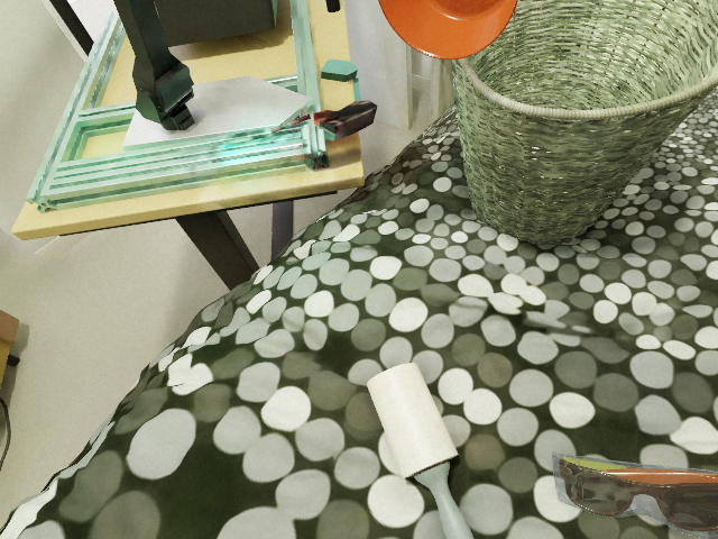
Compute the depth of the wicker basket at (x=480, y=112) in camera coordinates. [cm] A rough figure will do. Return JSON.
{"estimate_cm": 40}
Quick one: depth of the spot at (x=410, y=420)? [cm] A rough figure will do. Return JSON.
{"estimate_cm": 41}
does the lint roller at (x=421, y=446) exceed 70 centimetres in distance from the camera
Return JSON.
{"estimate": false}
